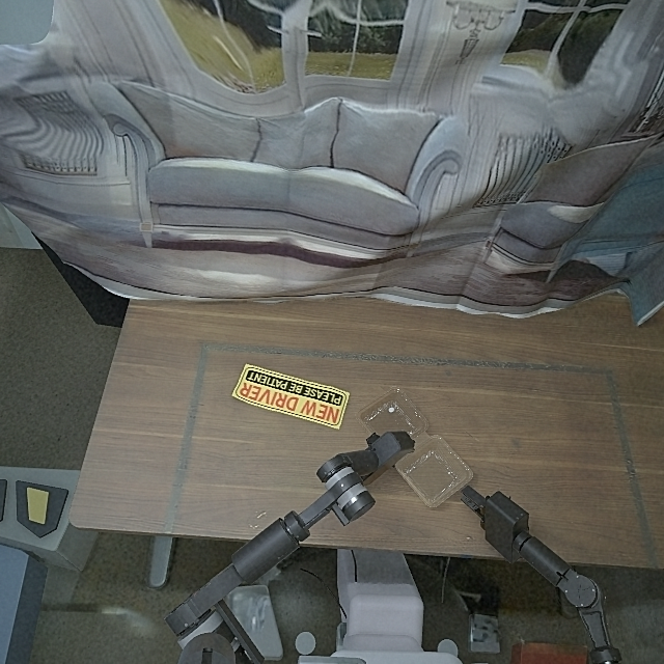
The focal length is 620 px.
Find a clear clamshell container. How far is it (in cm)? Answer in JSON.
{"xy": [435, 476], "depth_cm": 139.8}
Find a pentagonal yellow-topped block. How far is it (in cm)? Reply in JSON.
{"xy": [46, 510], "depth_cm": 183.6}
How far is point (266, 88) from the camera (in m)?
1.108
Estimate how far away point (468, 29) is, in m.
1.024
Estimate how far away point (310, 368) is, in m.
1.531
